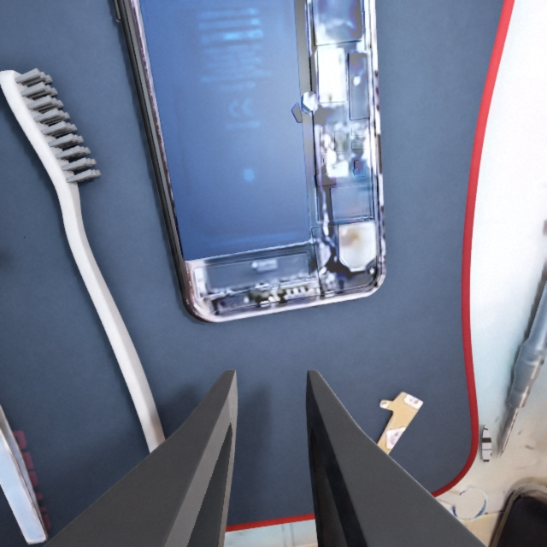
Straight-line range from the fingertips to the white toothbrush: 114 millimetres.
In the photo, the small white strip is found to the right of the gripper.
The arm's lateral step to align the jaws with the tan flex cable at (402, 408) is 58 millimetres right.
